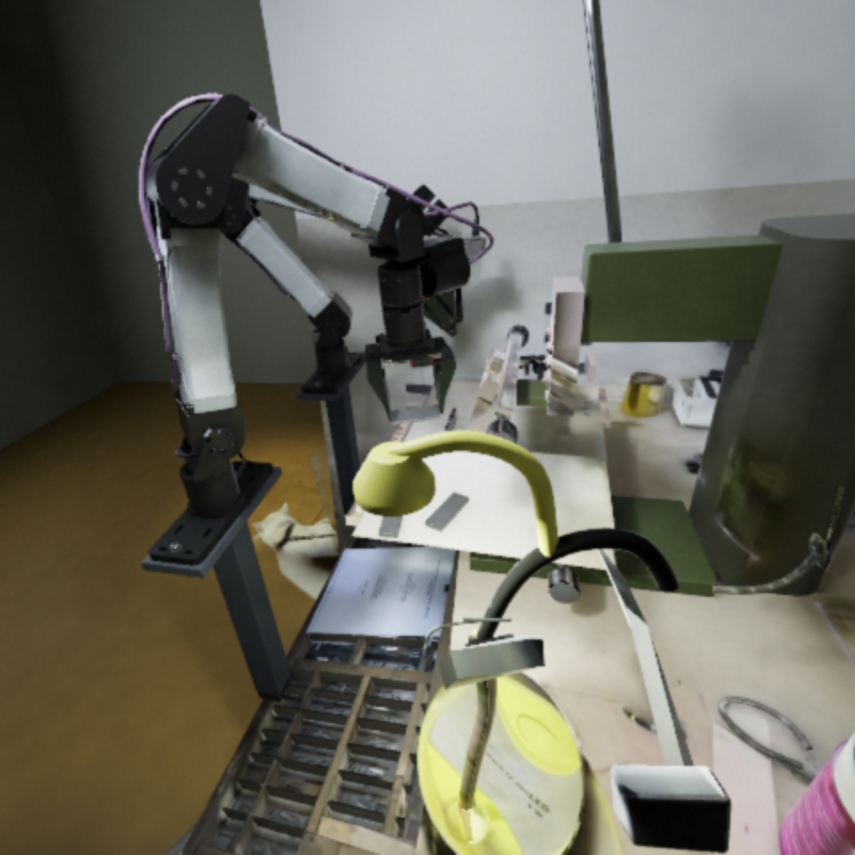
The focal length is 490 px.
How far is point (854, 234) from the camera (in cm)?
44.2
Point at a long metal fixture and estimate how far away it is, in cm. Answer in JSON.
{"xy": [494, 412], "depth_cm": 53.5}
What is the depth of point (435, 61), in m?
0.900
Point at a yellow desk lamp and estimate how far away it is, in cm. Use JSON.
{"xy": [512, 761], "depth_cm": 45.0}
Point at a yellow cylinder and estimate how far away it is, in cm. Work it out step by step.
Pixel: (636, 401)
Opposite edges: (638, 418), (648, 372)
Size in pixels = √((648 − 638)² + (418 − 372)²) = 47 px
Actual size ≈ 10.1 cm
Distance = focal length × actual size ÷ size in pixels = 490 × 10.1 ÷ 47 = 105.3 cm
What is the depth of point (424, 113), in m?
0.944
